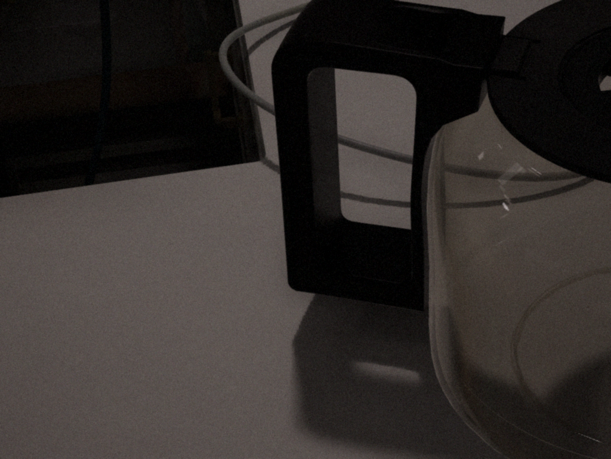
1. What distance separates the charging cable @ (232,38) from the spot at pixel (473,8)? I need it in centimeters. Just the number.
9.8
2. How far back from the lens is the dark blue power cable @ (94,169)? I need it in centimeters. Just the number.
156.3
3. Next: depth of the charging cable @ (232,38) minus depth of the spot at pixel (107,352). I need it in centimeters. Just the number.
11.1
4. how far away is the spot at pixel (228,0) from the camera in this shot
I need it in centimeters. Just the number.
84.3
